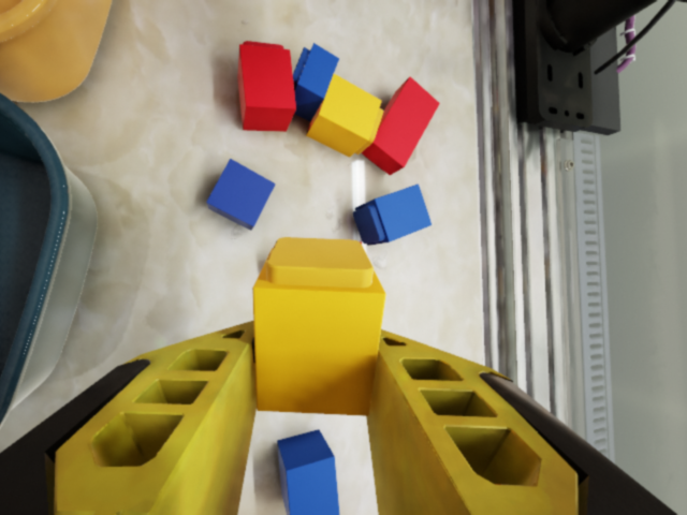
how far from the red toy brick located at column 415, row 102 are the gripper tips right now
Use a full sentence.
The red toy brick located at column 415, row 102 lies roughly 204 mm from the fingertips.
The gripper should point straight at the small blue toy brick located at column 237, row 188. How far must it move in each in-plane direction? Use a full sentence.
The planar move that aligns the end effector with the small blue toy brick located at column 237, row 188 is 50 mm to the left and 20 mm up.
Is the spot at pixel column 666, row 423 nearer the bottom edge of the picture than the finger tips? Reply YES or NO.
YES.
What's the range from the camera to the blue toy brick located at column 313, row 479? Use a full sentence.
Along the camera's viewing axis, the blue toy brick located at column 313, row 479 is 176 mm out.
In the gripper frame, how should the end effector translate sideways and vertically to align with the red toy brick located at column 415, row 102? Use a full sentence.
Aligning the claw with the red toy brick located at column 415, row 102 in the gripper's own frame takes 73 mm to the right and 66 mm up.
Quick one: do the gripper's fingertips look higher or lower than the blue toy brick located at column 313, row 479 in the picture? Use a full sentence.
The gripper's fingertips are higher in the picture.
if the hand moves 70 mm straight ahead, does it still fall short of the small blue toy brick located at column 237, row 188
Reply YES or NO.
YES
